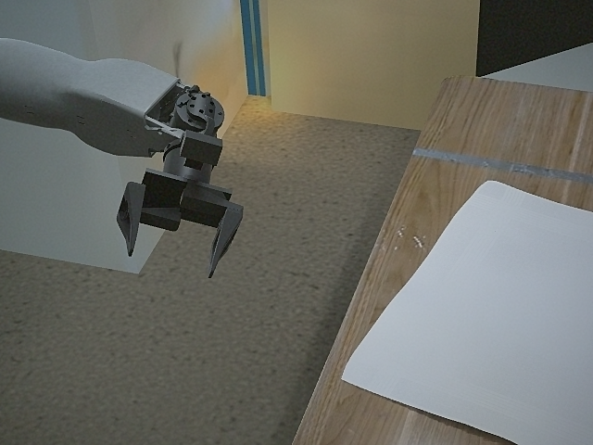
[request] Which one is more in the foreground, point (460, 76) or point (26, 277)? Answer in JSON.
[reply] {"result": "point (460, 76)"}
[request] Which is nearer to the camera, would you say: point (503, 349) or point (561, 199)? Answer in JSON.
[reply] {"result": "point (503, 349)"}
[request] What is the distance between point (409, 259) and point (561, 199), measured point to point (m)? Answer in JSON.
[reply] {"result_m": 0.24}
[request] If you stretched a string from point (106, 293) straight to point (460, 325), how long would it be (m)? Answer in JSON.
[reply] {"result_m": 1.52}
[request] Point (409, 259) or point (106, 293): which one is nearer the camera? Answer in JSON.
[reply] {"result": "point (409, 259)"}
[request] Please report the distance between the lens and point (460, 325). Use m. Answer in JSON.
[reply] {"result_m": 1.34}
[request] What is the Euclidean distance between point (503, 349) and point (460, 76) (m)? Answer in JSON.
[reply] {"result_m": 0.59}
